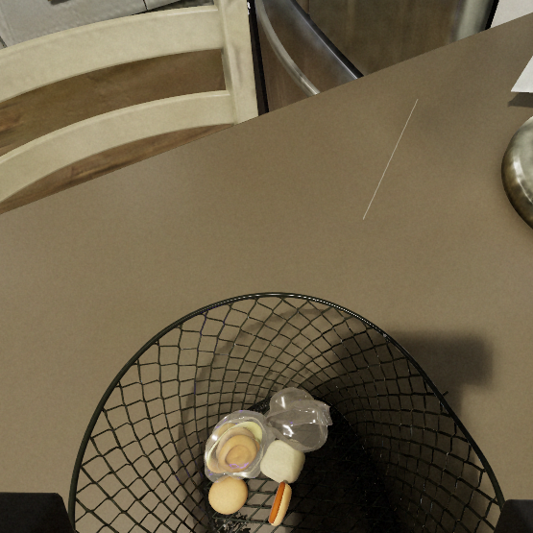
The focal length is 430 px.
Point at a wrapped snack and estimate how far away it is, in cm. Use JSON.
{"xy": [234, 460], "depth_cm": 26.5}
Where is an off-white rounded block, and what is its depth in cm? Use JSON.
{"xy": [286, 469], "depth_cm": 27.5}
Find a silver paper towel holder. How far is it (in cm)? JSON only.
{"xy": [527, 194], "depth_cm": 36.1}
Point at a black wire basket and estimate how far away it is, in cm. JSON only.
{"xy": [380, 513], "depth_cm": 27.2}
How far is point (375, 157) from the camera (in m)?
0.413
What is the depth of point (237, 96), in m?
0.564
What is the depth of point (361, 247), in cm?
36.7
